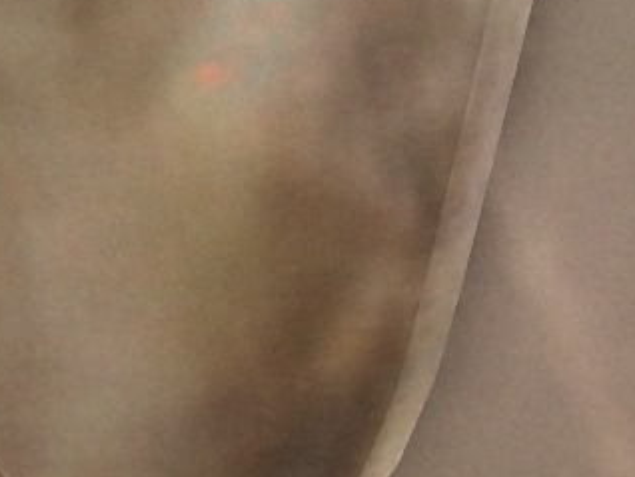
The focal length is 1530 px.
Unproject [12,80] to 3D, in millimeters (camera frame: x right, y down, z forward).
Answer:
(-23, -12, 112)

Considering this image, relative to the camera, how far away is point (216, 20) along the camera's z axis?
111 mm

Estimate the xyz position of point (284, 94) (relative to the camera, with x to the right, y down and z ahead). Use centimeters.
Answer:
(-0.2, -1.1, 11.4)

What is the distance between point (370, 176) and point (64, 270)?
0.025 meters

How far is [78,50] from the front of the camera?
0.365 ft

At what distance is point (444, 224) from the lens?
12.0 centimetres

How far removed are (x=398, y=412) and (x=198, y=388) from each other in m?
0.017

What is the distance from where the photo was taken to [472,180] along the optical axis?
0.120m

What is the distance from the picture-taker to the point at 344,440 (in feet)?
0.424

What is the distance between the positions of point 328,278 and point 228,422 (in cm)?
1.6

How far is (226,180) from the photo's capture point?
117 mm

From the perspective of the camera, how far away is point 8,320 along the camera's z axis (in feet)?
0.401

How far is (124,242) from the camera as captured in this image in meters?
0.119

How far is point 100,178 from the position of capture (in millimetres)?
116

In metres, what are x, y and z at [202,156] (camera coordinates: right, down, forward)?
(-0.009, -0.006, 0.116)

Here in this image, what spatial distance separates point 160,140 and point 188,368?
0.068 feet
